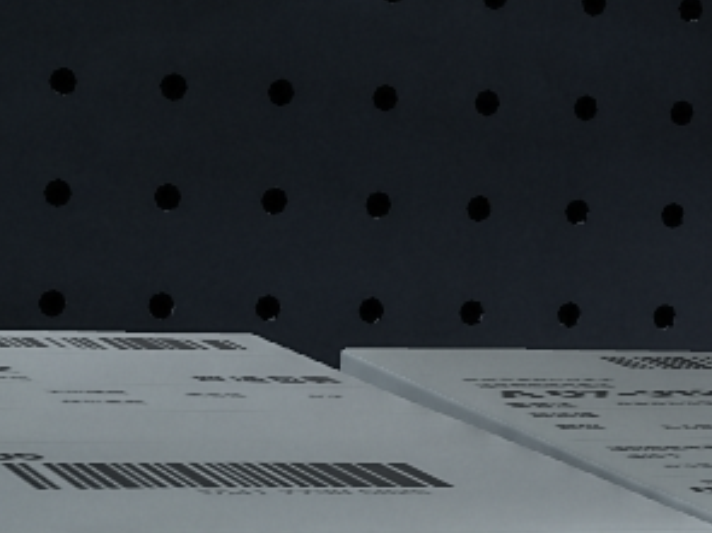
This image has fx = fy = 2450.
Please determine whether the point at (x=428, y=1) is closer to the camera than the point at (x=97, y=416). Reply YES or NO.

NO

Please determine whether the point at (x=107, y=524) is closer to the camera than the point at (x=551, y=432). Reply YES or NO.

YES

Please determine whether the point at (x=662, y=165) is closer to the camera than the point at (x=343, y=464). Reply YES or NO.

NO

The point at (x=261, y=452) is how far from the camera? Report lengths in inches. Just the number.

12.8

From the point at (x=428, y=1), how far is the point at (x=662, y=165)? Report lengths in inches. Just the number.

2.8

